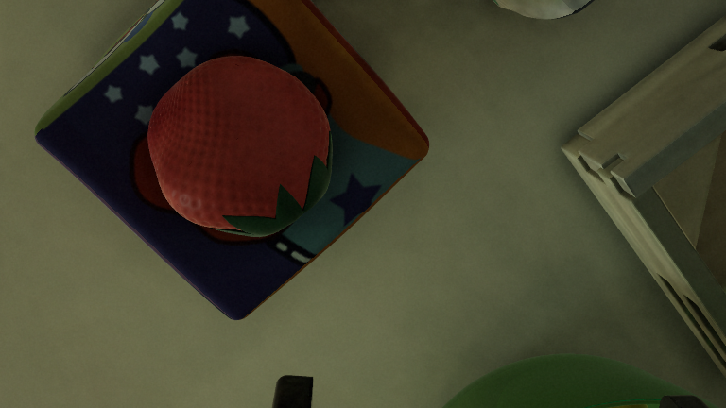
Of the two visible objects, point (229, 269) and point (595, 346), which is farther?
point (595, 346)

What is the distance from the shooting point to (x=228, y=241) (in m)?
0.226

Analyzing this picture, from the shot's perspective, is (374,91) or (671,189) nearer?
(374,91)

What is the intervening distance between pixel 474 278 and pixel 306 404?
0.198 metres

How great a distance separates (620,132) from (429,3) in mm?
84

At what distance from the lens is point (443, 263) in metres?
0.326

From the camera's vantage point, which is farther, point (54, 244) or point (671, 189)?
point (54, 244)

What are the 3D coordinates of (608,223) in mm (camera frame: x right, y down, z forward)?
(101, 8, 331)

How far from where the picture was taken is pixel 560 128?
0.315 metres

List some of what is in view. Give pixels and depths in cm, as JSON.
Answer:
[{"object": "red fruit", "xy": [250, 150], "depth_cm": 18.4}]

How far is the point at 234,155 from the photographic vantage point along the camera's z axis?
0.602 ft

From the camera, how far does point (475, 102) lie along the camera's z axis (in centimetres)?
30.6

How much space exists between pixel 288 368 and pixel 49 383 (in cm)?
9.4

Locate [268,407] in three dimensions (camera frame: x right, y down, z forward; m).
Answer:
(-0.039, 0.085, 0.335)

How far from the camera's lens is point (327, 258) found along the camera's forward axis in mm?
317

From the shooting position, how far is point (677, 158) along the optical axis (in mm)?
266

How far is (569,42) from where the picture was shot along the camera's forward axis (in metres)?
0.304

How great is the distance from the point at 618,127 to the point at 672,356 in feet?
0.402
